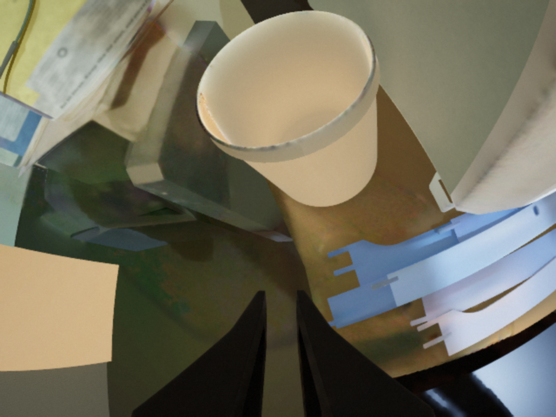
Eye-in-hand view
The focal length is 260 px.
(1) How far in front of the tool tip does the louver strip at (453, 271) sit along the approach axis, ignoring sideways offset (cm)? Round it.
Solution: 5 centimetres.
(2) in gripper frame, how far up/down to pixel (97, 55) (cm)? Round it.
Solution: Up 16 centimetres.
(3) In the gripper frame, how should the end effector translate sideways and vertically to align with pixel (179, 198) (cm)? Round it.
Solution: Left 17 centimetres, down 8 centimetres.
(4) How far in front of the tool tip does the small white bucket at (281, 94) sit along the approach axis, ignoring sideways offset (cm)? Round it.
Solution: 17 centimetres.
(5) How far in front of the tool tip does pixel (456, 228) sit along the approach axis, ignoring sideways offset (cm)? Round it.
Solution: 8 centimetres.
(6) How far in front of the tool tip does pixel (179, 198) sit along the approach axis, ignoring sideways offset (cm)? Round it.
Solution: 30 centimetres.
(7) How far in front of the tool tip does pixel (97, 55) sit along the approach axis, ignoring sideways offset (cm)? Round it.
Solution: 21 centimetres.
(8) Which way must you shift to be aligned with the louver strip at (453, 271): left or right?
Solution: Right.
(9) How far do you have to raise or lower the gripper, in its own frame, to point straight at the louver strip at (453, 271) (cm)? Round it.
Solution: Down 4 centimetres.
